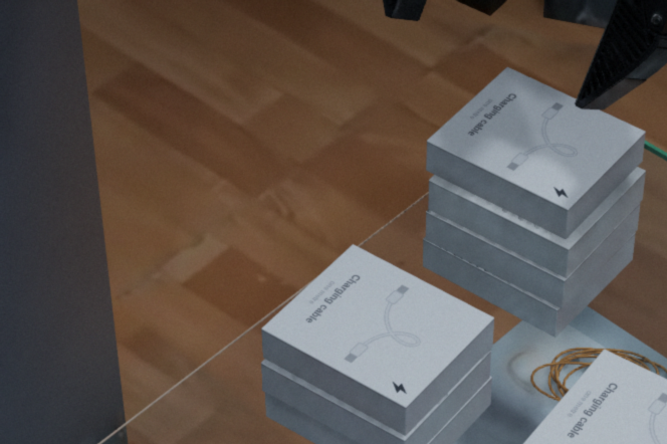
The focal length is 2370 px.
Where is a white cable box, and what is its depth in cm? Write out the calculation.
Pixel: (397, 354)
Endpoints: (299, 293), (458, 381)
Size in the image = √((458 - 299)² + (381 - 293)²) = 182 px
True size ≈ 8.3 cm
Distance from the camera = focal length · true size / size in the image = 2370 · 8.3 / 182 = 108.1 cm
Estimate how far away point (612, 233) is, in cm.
113.7
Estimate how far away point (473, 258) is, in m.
1.140
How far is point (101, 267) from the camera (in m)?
2.122
